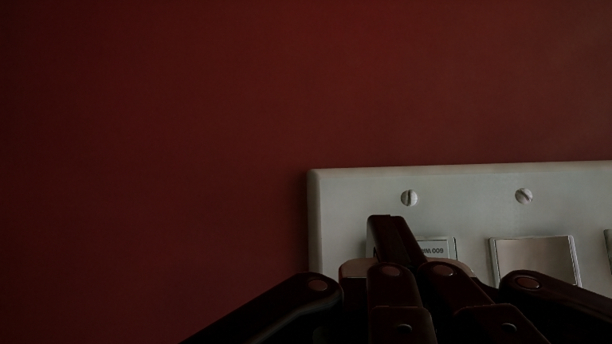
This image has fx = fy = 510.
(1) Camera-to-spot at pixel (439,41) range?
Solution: Around 9.1in.
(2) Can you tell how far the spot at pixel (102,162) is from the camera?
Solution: It's roughly 8.6in from the lens.
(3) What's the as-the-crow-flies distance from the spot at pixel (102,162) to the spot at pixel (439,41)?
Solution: The distance is about 6.2in.
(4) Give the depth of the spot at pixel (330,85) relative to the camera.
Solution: About 8.9in.
